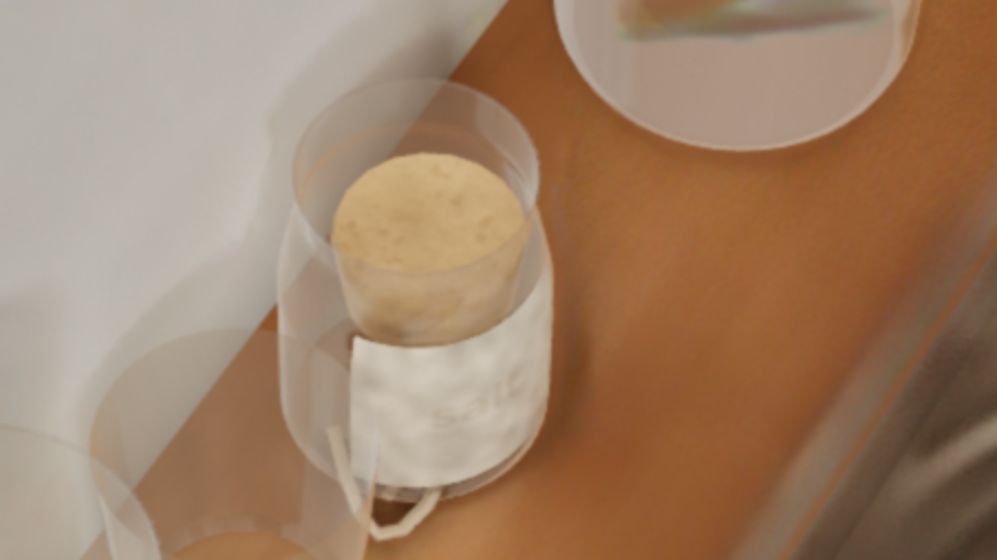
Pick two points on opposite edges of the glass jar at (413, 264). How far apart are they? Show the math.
True size ≈ 14.6 cm
Opposite edges: (405, 77), (425, 517)
Size in the image = √((425 − 405)² + (517 − 77)²) = 440 px
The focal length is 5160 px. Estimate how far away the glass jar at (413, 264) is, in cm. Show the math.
Depth = focal length × true size / size in the image = 5160 × 14.6 / 440 = 171.2 cm
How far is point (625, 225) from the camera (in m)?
1.74
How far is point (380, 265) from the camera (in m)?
1.61
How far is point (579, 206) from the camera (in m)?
1.75
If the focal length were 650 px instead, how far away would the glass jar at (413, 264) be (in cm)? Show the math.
Depth = focal length × true size / size in the image = 650 × 14.6 / 440 = 21.6 cm
